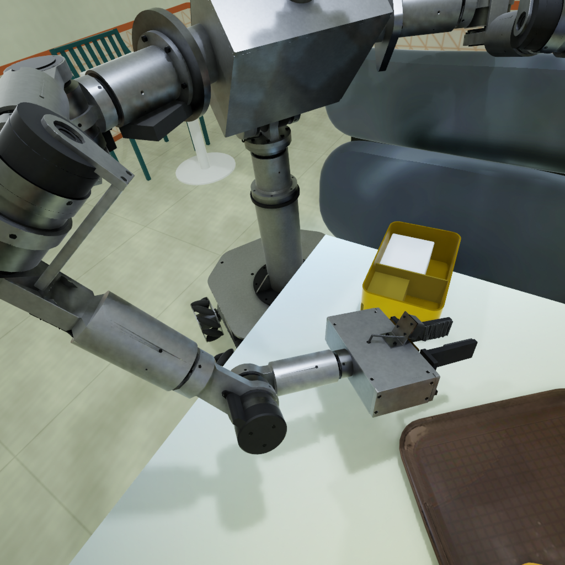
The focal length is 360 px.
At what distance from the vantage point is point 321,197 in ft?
3.845

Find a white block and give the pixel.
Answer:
(406, 257)

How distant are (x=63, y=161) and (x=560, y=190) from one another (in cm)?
93.3

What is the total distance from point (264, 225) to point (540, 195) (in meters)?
0.690

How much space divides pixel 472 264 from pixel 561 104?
40.2cm

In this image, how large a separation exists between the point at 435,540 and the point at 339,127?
2.984 feet

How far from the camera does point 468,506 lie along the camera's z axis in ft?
1.522

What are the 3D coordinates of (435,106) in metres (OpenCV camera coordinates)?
(0.354, -0.409, 0.837)

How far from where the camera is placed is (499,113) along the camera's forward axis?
0.780 meters

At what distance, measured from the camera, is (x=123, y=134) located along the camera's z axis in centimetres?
58.6

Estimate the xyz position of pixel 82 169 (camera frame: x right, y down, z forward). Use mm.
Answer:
(-130, -74, 235)

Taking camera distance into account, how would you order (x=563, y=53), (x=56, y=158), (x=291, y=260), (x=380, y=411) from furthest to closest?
(x=291, y=260), (x=563, y=53), (x=380, y=411), (x=56, y=158)

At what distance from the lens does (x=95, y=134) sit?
521mm

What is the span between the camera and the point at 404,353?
1.472 feet

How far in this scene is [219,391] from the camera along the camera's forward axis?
374 millimetres

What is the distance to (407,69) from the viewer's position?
848 millimetres

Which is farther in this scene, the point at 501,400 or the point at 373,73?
the point at 373,73

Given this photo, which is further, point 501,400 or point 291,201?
point 291,201
